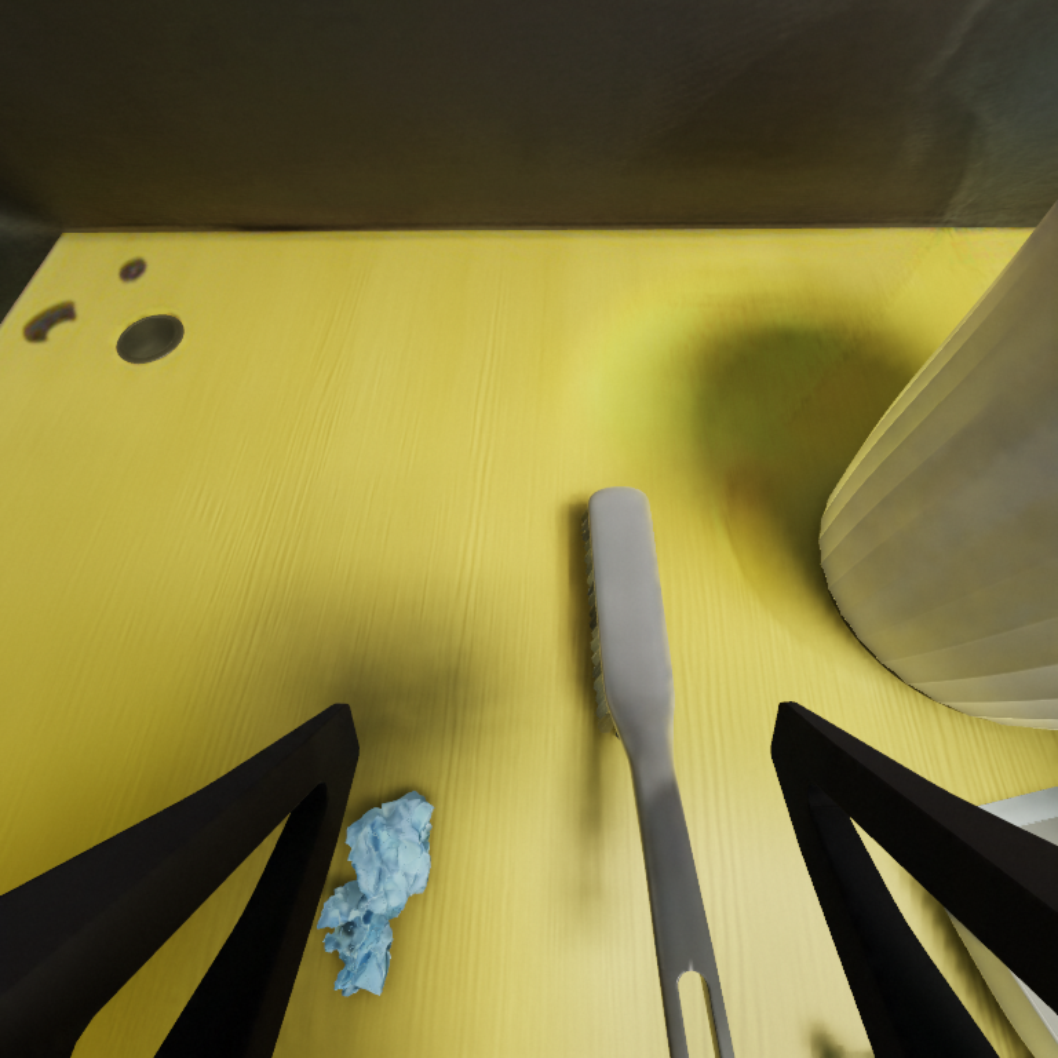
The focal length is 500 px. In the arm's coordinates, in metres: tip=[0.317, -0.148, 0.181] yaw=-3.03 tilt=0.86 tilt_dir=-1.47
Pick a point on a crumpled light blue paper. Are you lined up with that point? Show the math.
Crumpled light blue paper: at (361, 933)
Going straight down, the gripper lands at: (553, 753)
Offset right in the picture ≈ -0.092 m
Offset up in the picture ≈ -0.079 m
Picture right, in the arm's axes = (cos(yaw), sin(yaw)) = (cos(-3.03), sin(-3.03)) = (-0.994, -0.111)
Picture up, in the arm's axes = (-sin(yaw), cos(yaw)) = (0.111, -0.994)
Move = offset right * picture right + offset up * picture up = -0.092 * (-0.994, -0.111) + (-0.079) * (0.111, -0.994) = (0.083, 0.089) m
New position = tip + move = (0.317, -0.148) + (0.083, 0.089) = (0.400, -0.059) m
Distance to move = sqrt(0.083^2 + 0.089^2) = 0.122 m
Lined up (within 0.02 m)? 0.122 >= 0.02, so no
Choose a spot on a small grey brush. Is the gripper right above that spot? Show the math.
Small grey brush: at (609, 518)
Going straight down, the gripper lands at: (553, 753)
Offset right in the picture ≈ 0.032 m
Offset up in the picture ≈ 0.119 m
Picture right, in the arm's axes = (cos(yaw), sin(yaw)) = (cos(-3.03), sin(-3.03)) = (-0.994, -0.111)
Picture up, in the arm's axes = (-sin(yaw), cos(yaw)) = (0.111, -0.994)
Move = offset right * picture right + offset up * picture up = 0.032 * (-0.994, -0.111) + 0.119 * (0.111, -0.994) = (-0.019, -0.122) m
New position = tip + move = (0.317, -0.148) + (-0.019, -0.122) = (0.298, -0.270) m
Distance to move = sqrt((-0.019)^2 + (-0.122)^2) = 0.123 m
Lined up (within 0.02 m)? 0.123 >= 0.02, so no
